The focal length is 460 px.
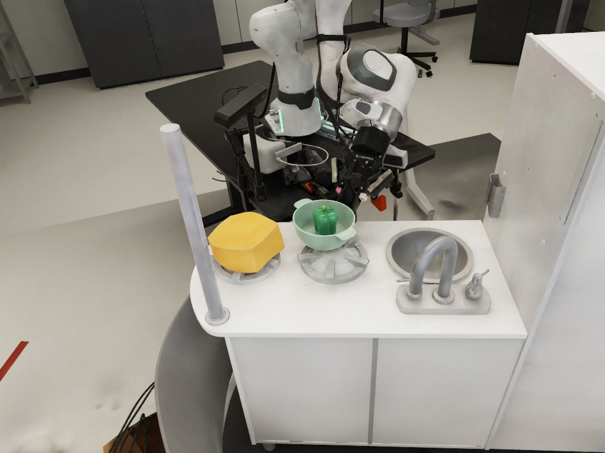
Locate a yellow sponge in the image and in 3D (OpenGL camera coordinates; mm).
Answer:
[231, 237], at (-132, -20, -850)

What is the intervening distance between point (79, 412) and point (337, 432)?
3.810 ft

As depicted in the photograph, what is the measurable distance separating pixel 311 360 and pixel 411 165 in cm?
81.4

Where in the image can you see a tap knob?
(476, 285)

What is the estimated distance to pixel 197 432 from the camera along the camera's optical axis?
82.0 centimetres

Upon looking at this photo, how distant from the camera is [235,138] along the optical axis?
119.8 centimetres

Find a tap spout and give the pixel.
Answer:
(420, 261)

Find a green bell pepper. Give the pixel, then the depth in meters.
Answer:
(329, 223), 0.859 meters

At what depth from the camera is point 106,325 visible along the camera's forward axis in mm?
1984

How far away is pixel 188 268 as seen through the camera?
2228mm

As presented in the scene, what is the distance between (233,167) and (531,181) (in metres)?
0.98

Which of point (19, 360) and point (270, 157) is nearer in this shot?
point (270, 157)

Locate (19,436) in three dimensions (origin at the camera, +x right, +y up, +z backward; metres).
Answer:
(-0.999, -0.741, -1.612)

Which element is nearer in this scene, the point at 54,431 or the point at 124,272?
the point at 54,431

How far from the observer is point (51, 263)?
2.34 metres

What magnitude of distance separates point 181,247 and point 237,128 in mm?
1295

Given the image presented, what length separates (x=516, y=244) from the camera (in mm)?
773

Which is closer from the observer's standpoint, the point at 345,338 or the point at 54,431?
the point at 345,338

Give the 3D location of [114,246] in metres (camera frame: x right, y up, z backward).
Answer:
(-0.994, -0.105, -2.413)

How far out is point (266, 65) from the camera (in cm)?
223.7

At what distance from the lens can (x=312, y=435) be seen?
3.181ft
